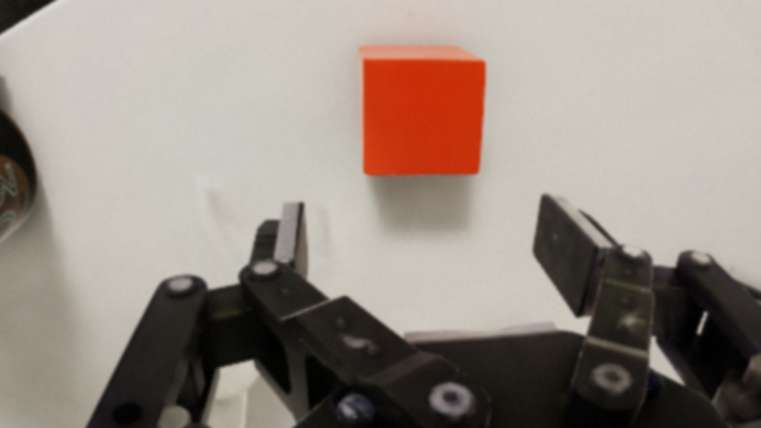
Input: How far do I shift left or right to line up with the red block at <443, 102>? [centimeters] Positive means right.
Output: 1.5
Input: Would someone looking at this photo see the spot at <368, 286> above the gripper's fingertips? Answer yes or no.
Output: no
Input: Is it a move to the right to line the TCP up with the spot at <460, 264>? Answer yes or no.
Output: yes
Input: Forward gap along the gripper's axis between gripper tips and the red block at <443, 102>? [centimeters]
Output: 5.1
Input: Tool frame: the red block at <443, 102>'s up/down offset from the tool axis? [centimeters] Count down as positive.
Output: -2.6
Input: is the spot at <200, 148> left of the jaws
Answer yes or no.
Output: yes
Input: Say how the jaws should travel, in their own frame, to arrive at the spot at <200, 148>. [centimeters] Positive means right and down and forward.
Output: (-9.8, 1.3, 10.3)
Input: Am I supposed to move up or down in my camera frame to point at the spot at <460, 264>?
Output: down
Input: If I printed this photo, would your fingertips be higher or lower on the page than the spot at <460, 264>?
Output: higher
